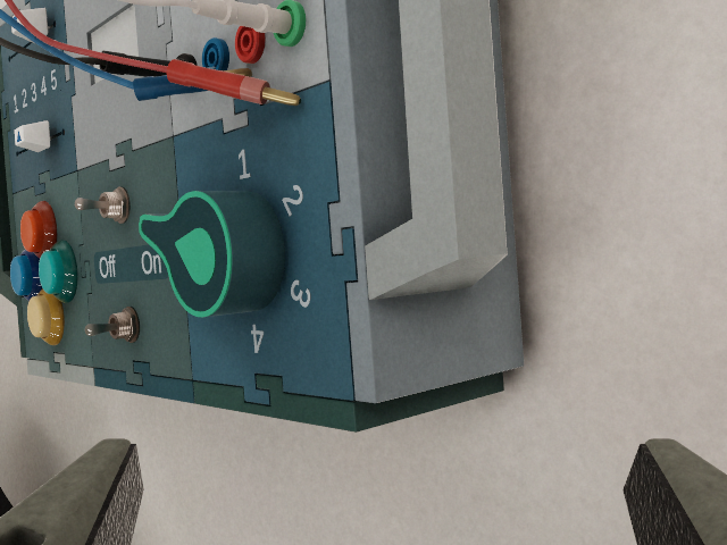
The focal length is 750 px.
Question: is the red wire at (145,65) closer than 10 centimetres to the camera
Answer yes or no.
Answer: no

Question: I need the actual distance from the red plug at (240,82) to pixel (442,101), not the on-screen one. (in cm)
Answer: ~7.6 centimetres

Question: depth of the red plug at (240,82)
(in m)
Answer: ~0.243 metres

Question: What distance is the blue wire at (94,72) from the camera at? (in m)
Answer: ~0.260 metres

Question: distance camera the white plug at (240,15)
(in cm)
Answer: ~22.6 centimetres

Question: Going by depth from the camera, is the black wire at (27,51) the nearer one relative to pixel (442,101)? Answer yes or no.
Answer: no

